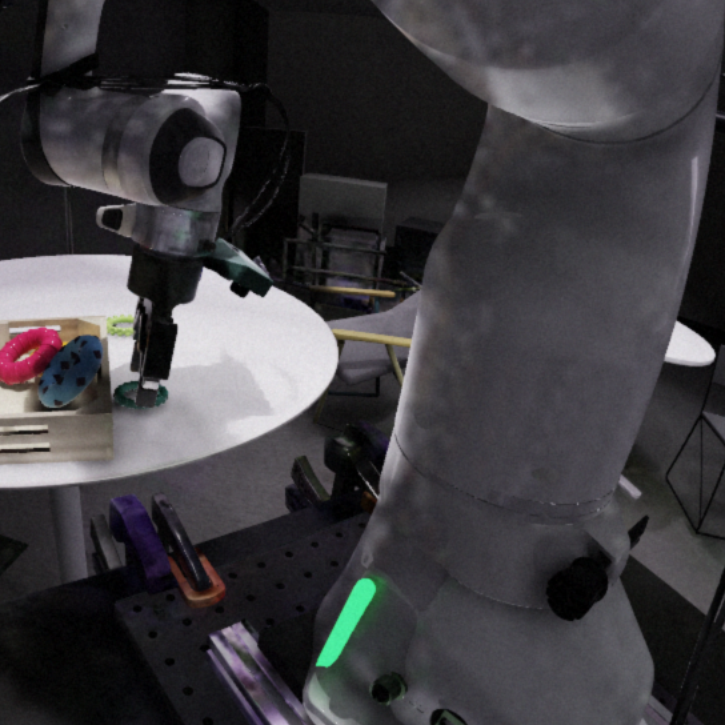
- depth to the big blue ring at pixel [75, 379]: 22 in
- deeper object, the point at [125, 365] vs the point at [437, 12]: The point at [125, 365]
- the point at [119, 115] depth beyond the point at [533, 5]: 13 in
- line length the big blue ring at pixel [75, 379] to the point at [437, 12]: 21 in
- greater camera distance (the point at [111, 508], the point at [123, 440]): The point at [123, 440]
